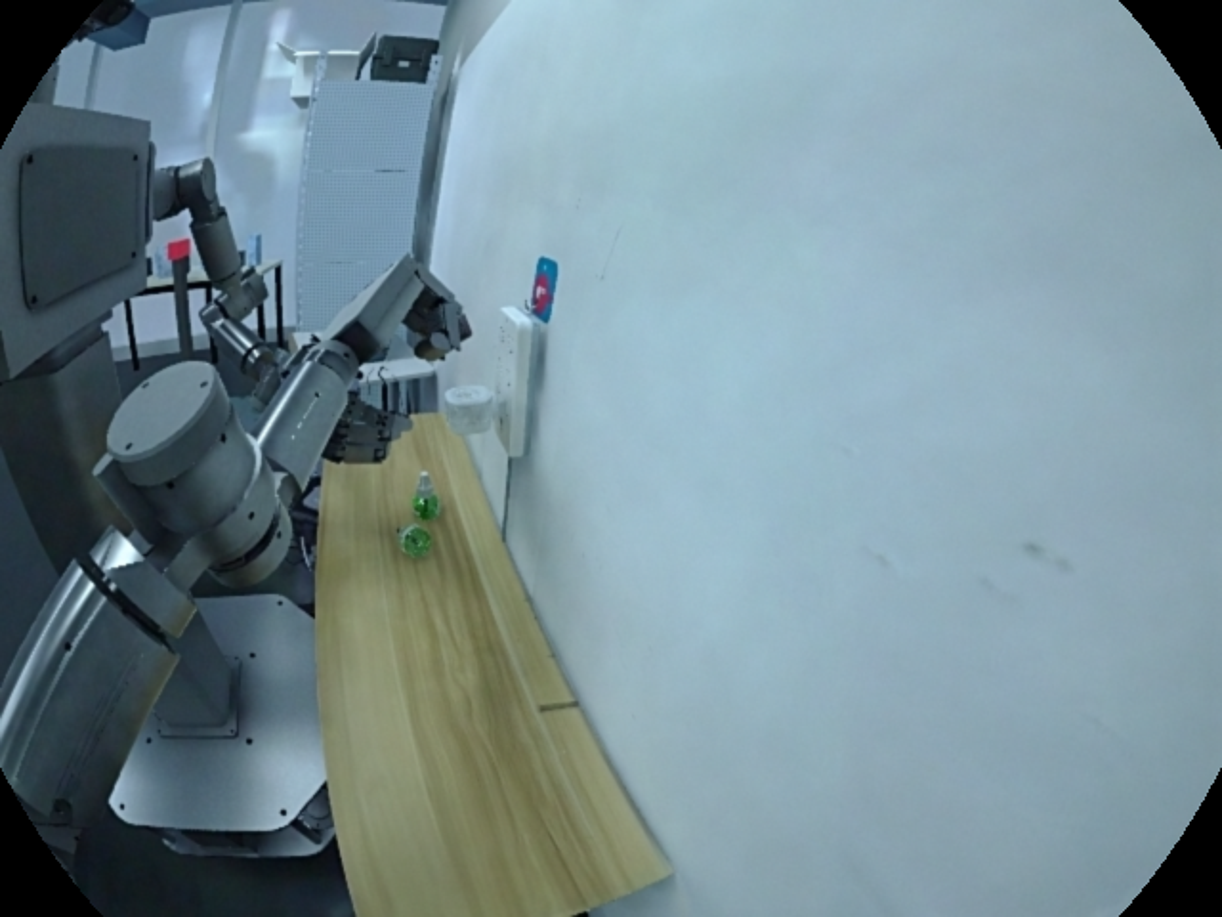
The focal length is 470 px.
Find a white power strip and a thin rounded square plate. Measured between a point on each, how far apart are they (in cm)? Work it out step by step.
White power strip: pixel (510, 432), depth: about 57.5 cm
Thin rounded square plate: pixel (543, 272), depth: about 53.6 cm
Gap in the image plane: about 19.8 cm
Depth gap = 57.5 - 53.6 = 3.9 cm
Straight-line distance = sqrt(gap in the image plane^2 + depth gap^2) = sqrt(19.8^2 + 3.9^2) = 20.2 cm
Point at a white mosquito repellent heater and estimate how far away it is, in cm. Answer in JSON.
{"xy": [474, 411], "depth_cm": 54.1}
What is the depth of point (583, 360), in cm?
45.1
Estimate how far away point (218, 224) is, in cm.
54.7
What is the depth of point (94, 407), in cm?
28.9
